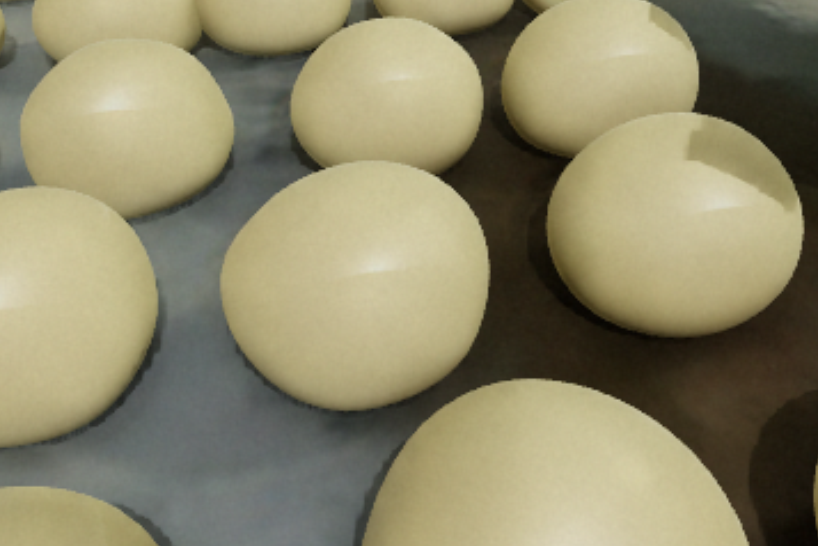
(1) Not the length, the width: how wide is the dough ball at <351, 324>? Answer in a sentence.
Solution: My estimate is 0.056 metres.
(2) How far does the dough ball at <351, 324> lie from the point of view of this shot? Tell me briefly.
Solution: Close to 0.183 metres.
